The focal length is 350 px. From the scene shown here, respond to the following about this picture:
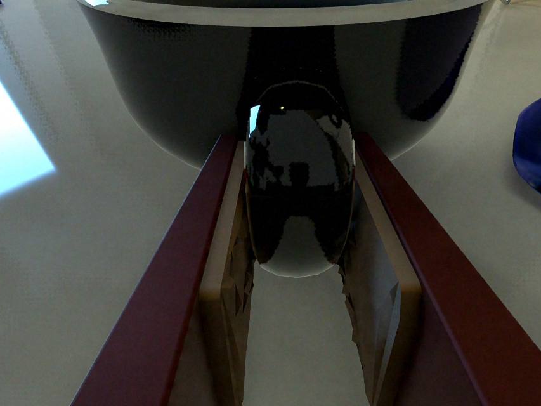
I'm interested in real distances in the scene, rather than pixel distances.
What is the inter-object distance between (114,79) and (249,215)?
2.38 inches

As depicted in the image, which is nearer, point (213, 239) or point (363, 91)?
point (213, 239)

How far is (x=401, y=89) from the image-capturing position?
2.65 inches

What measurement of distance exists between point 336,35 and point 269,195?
0.031 m

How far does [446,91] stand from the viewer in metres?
0.078

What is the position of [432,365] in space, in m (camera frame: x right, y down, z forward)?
(0.014, 0.014, 0.030)

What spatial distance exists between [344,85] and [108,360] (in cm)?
5.6

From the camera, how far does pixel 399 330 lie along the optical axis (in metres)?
0.033

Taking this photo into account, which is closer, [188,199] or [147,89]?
[188,199]

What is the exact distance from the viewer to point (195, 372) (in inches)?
1.20

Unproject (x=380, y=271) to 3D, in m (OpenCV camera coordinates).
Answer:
(0.012, 0.007, 0.037)

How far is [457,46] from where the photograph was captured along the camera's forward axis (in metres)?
0.069

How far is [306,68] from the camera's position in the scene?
0.060 m

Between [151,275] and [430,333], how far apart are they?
0.086 ft

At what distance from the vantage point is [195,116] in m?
0.071

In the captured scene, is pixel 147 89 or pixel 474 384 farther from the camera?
pixel 147 89

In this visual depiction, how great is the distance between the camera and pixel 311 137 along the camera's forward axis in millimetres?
43
